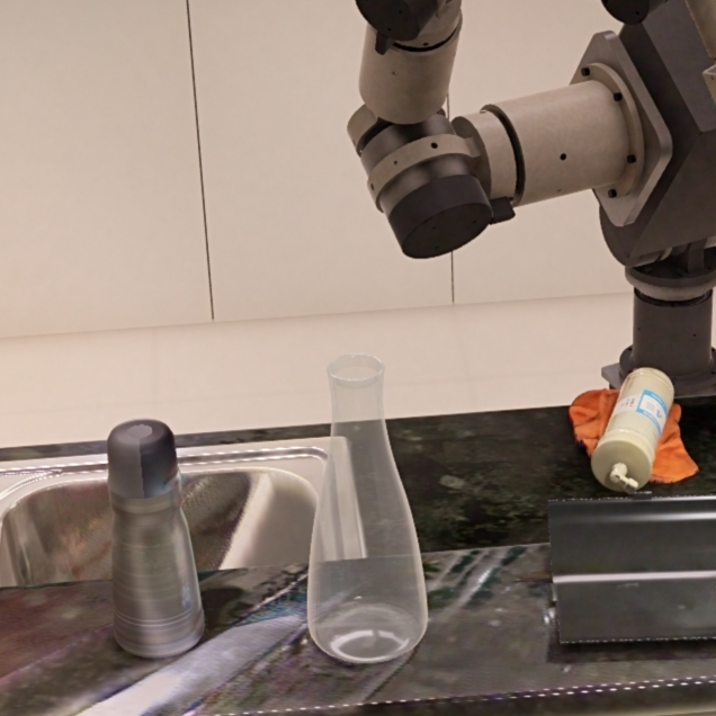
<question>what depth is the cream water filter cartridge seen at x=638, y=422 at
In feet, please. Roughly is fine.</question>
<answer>8ft</answer>
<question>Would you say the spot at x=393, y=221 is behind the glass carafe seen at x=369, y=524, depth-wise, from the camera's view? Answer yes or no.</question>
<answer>yes</answer>
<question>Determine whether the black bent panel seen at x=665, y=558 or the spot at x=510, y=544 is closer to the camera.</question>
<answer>the black bent panel seen at x=665, y=558</answer>
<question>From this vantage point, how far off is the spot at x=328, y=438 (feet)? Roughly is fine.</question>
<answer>9ft</answer>
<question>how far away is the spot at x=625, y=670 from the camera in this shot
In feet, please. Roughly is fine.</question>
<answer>6ft</answer>
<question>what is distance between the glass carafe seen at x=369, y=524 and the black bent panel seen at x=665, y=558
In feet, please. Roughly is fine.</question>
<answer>1ft</answer>
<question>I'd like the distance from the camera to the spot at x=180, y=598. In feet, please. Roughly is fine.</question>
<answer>6ft</answer>
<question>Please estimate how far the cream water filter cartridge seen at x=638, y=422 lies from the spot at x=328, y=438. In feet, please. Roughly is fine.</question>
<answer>1ft</answer>
